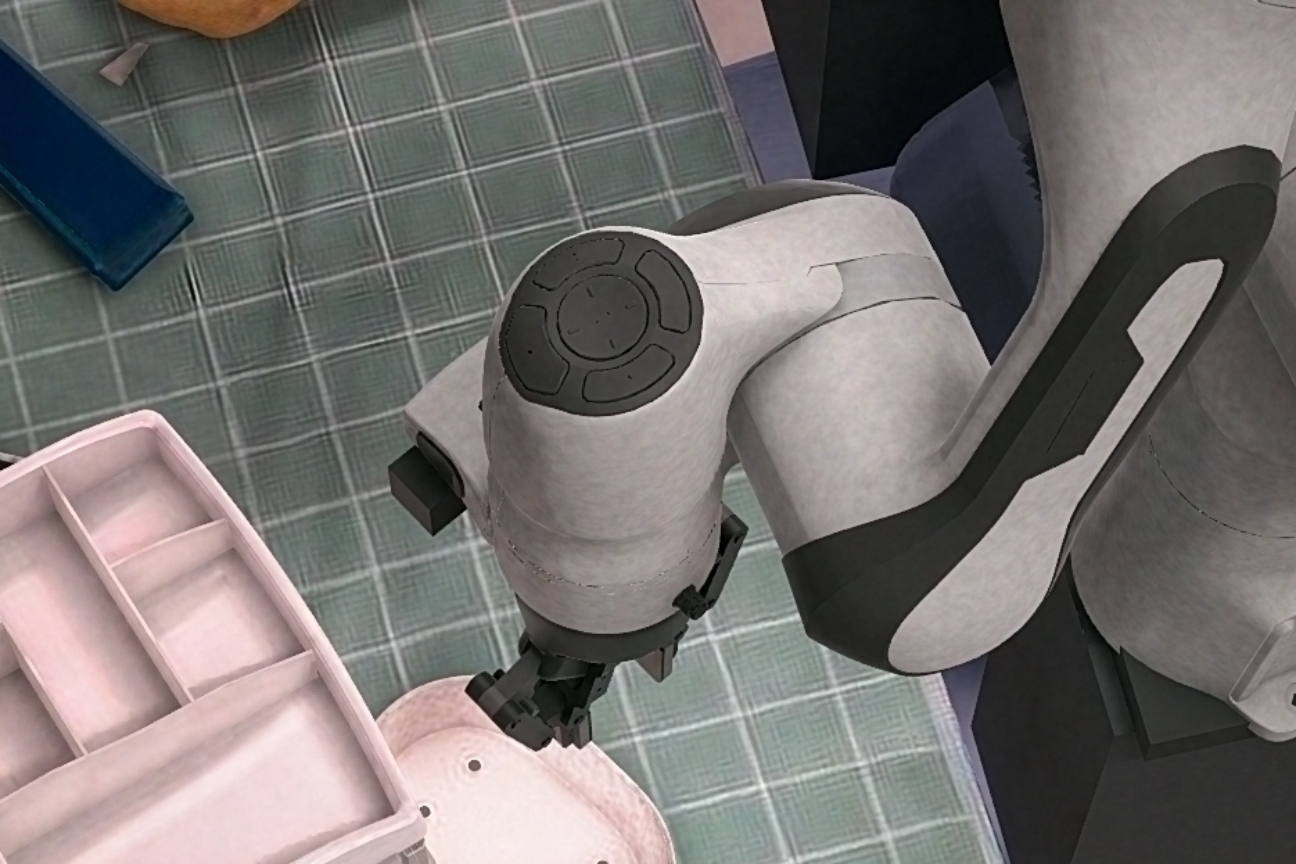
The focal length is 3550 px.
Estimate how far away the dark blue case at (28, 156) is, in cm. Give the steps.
Actual span ~ 5.6 cm
Edge pixels: (1, 186), (78, 105)
Apparent span = sqrt((78 - 1)**2 + (186 - 105)**2) = 112 px
Distance from the camera = focal length * actual span / apparent span = 3550 * 5.6 / 112 = 177.5 cm
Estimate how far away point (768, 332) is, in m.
1.234
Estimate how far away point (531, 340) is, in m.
1.210
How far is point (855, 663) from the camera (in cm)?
164.3
